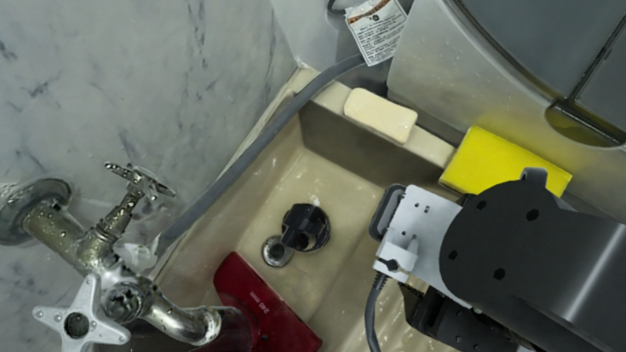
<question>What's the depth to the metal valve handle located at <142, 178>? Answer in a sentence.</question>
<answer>In this image, the depth of the metal valve handle located at <142, 178> is roughly 25.8 centimeters.</answer>
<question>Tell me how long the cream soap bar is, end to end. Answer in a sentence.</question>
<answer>Physically, the cream soap bar is about 8.7 centimeters in length.</answer>
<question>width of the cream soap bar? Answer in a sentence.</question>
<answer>For the cream soap bar, the width is 4.2 centimeters.</answer>
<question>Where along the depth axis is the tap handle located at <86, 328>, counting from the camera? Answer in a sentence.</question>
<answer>The range from the camera to the tap handle located at <86, 328> is 20.2 centimeters.</answer>
